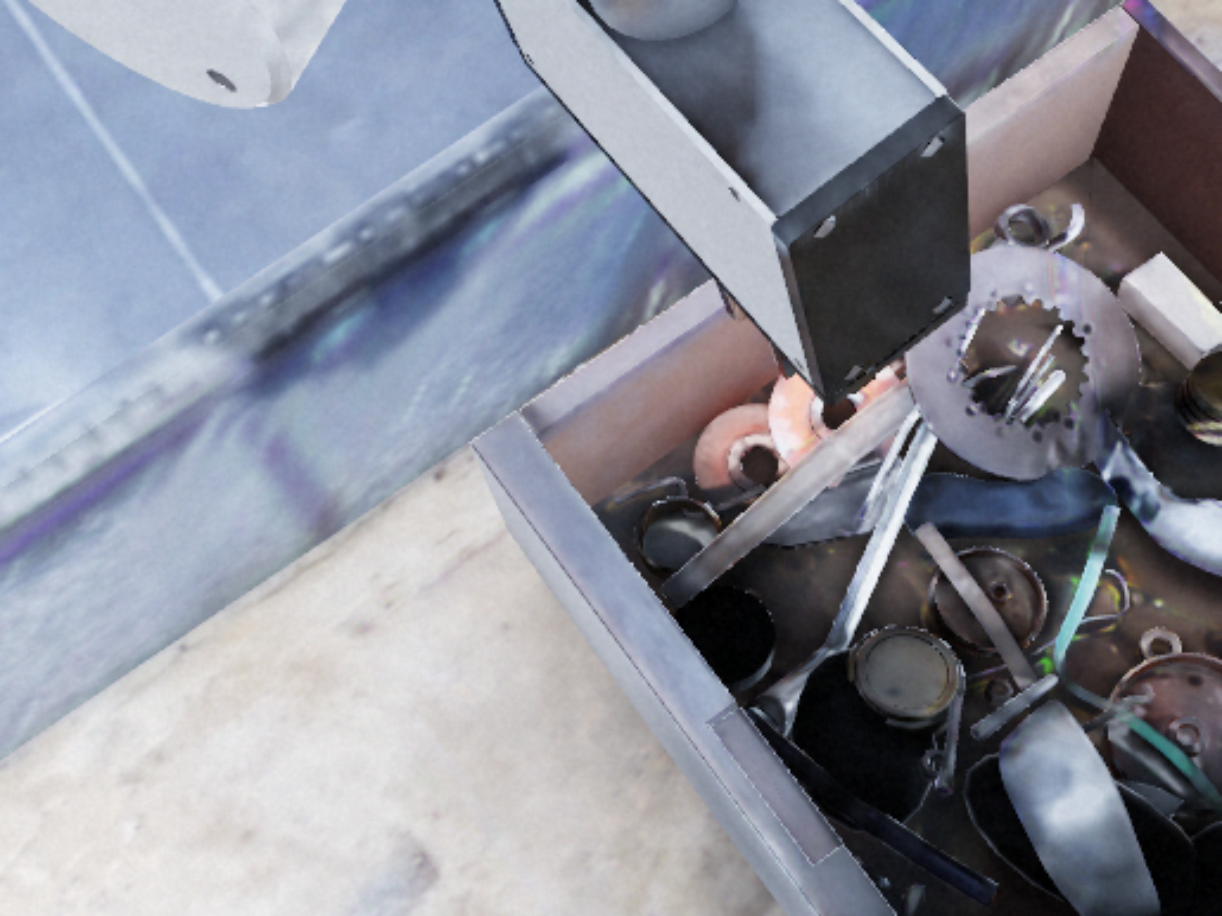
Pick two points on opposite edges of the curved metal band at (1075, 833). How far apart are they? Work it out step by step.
Physical span: about 3.3 cm
Endpoints: (1035, 847), (1129, 816)
Span in the image = sqrt((1129 - 1035)^2 + (847 - 816)^2) = 99 px
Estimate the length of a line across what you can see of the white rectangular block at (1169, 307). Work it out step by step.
Physical span: about 4.5 cm
Endpoints: (1133, 270), (1214, 352)
Span in the image = sqrt((1214 - 1133)^2 + (352 - 270)^2) = 115 px
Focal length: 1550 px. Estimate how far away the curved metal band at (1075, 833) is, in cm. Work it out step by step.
Distance = focal length * physical span / span in the image = 1550 * 3.3 / 99 = 51.7 cm
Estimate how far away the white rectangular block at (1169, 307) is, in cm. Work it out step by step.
Distance = focal length * physical span / span in the image = 1550 * 4.5 / 115 = 60.7 cm
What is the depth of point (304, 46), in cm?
19.8
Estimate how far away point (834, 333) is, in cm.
34.7
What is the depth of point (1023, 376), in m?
0.63
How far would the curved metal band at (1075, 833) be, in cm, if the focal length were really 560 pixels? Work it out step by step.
Distance = focal length * physical span / span in the image = 560 * 3.3 / 99 = 18.7 cm
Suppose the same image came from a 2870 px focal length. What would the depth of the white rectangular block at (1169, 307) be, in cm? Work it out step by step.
Distance = focal length * physical span / span in the image = 2870 * 4.5 / 115 = 112.3 cm
